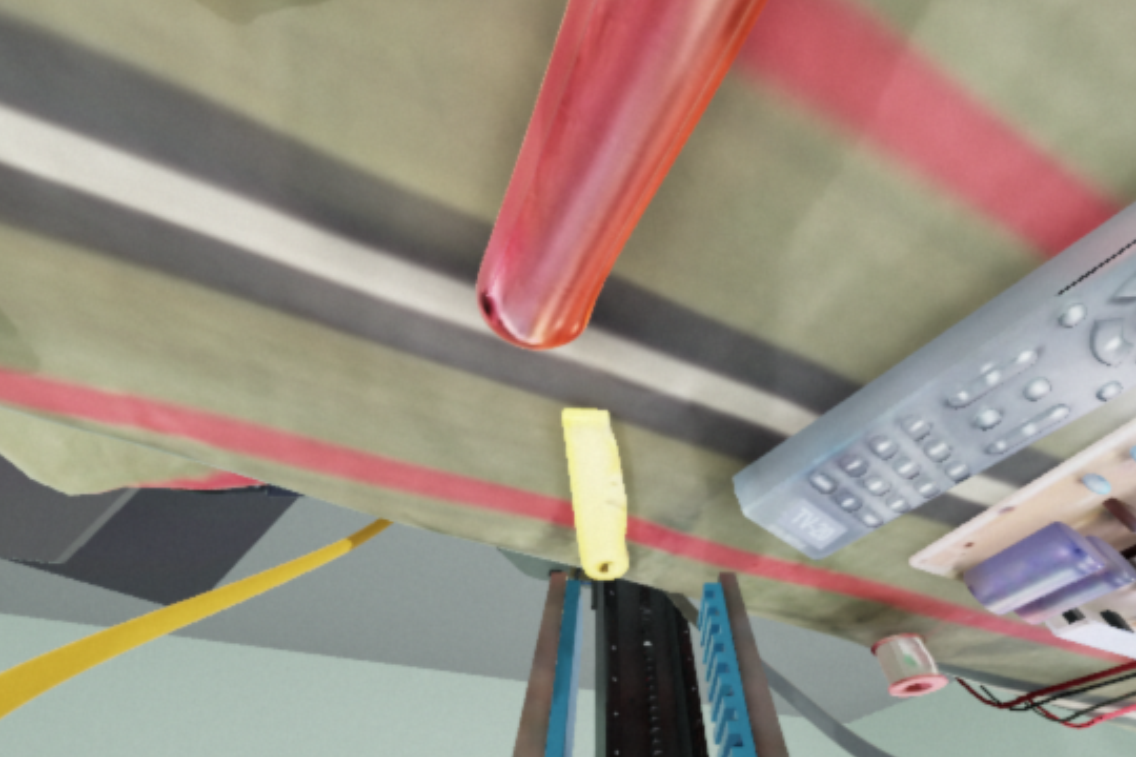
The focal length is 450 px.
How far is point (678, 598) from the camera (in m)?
0.203
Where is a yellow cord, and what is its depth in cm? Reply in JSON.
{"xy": [32, 673], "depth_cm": 6.7}
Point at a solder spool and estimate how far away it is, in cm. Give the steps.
Pixel: (897, 661)
Endpoints: (895, 635), (921, 693)
Apparent size = sqrt((921 - 895)**2 + (693 - 635)**2) = 64 px
Real size ~ 3.3 cm
Depth = focal length * real size / apparent size = 450 * 3.3 / 64 = 23.2 cm
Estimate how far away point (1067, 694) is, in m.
0.321
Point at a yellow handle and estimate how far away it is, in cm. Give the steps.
Pixel: (585, 455)
Endpoints: (572, 496), (624, 489)
Apparent size = sqrt((624 - 572)**2 + (496 - 489)**2) = 52 px
Real size ~ 1.7 cm
Depth = focal length * real size / apparent size = 450 * 1.7 / 52 = 14.7 cm
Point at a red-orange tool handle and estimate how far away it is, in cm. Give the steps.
Pixel: (583, 144)
Endpoints: (545, 75), (681, 149)
Apparent size = sqrt((681 - 545)**2 + (149 - 75)**2) = 155 px
Real size ~ 2.2 cm
Depth = focal length * real size / apparent size = 450 * 2.2 / 155 = 6.4 cm
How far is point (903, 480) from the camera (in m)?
0.129
